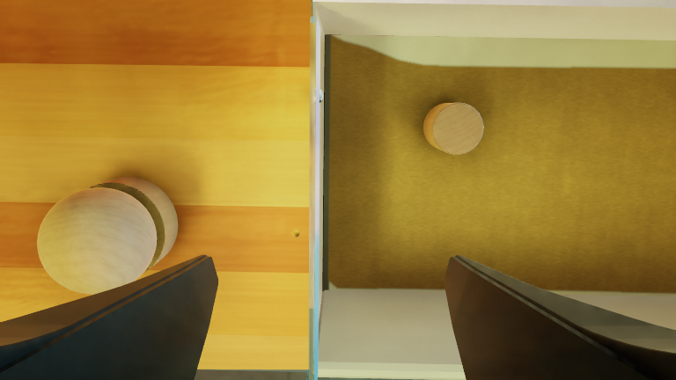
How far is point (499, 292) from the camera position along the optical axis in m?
0.089

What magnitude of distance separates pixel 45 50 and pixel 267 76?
0.093 metres

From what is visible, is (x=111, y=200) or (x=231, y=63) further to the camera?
(x=231, y=63)

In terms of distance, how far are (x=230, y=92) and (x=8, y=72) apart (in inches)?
3.70

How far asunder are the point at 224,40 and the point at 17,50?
88 mm

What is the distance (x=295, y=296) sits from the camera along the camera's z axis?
0.218 metres

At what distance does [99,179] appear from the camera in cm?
21.0

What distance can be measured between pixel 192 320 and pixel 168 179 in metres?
0.114

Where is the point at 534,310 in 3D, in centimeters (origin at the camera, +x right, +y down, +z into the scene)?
(3.1, 1.9, 7.5)

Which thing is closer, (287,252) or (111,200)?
(111,200)

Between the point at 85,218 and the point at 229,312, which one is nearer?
the point at 85,218

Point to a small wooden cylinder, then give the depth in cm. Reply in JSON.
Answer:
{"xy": [465, 123], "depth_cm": 26.4}

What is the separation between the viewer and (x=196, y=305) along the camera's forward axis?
4.41 inches

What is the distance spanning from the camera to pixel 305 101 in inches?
7.99

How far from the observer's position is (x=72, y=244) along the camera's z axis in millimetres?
165

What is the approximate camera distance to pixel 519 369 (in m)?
0.081

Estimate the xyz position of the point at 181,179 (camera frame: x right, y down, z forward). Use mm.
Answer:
(-68, -4, 210)

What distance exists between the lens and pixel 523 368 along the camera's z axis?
80 mm
